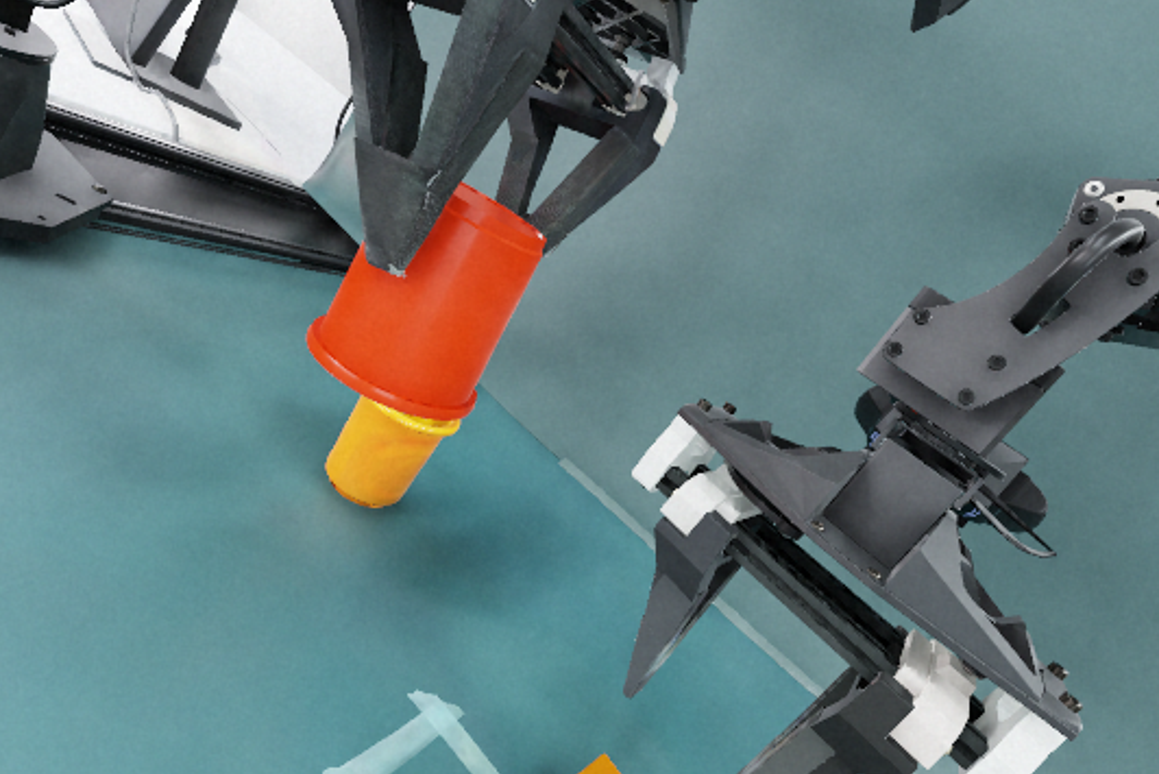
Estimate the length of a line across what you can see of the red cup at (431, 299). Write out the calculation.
Physical size ≈ 8.1 cm
Opposite edges: (371, 400), (492, 199)
Size in pixels = √((492 - 371)² + (400 - 199)²) = 235 px
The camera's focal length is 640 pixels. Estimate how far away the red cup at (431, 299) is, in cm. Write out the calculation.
Distance from the camera = focal length · physical size / size in pixels = 640 · 8.1 / 235 = 22.1 cm
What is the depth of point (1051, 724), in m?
0.18
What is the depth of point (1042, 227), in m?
0.48
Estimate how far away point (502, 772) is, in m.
0.28
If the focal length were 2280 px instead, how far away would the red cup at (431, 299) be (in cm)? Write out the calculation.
Distance from the camera = focal length · physical size / size in pixels = 2280 · 8.1 / 235 = 78.6 cm
